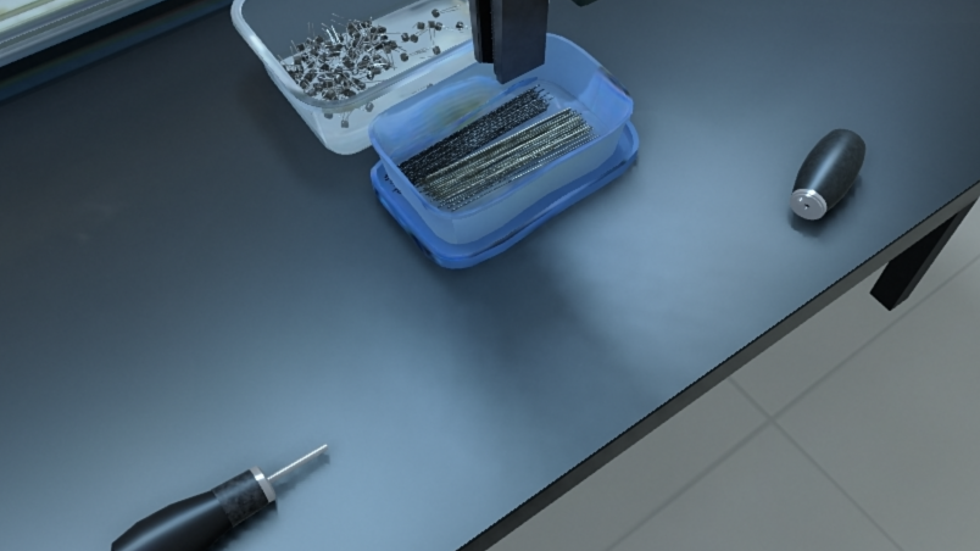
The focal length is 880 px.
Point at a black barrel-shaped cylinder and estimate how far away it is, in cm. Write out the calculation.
Location: (840, 172)
Edge pixels: (798, 214), (855, 134)
Size in the image = sqrt((855 - 798)^2 + (214 - 134)^2) = 98 px
True size: about 5.2 cm
Distance from the camera = focal length * true size / size in the image = 880 * 5.2 / 98 = 46.7 cm
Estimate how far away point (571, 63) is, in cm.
47.3
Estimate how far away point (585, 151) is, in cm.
43.4
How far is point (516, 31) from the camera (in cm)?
37.2
